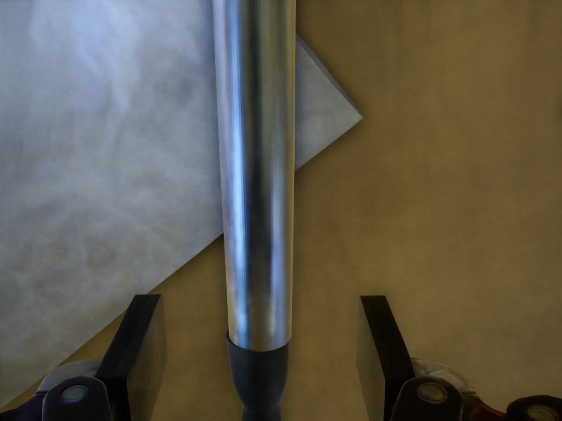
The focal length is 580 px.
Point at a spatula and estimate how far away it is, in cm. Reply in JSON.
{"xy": [270, 108], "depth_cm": 14.5}
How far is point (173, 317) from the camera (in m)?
0.20
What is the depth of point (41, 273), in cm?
18.6
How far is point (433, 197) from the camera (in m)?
0.18
